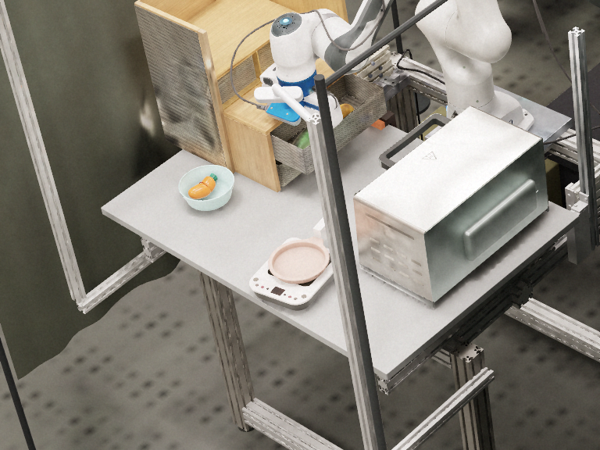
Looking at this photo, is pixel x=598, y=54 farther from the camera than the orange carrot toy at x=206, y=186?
yep

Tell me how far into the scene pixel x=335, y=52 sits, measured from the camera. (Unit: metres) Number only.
4.61

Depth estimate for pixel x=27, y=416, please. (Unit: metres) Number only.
5.72

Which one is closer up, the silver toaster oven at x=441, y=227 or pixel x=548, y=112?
silver toaster oven at x=441, y=227

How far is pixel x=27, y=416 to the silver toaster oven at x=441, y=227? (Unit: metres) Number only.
1.71

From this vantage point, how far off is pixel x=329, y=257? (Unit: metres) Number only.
4.64

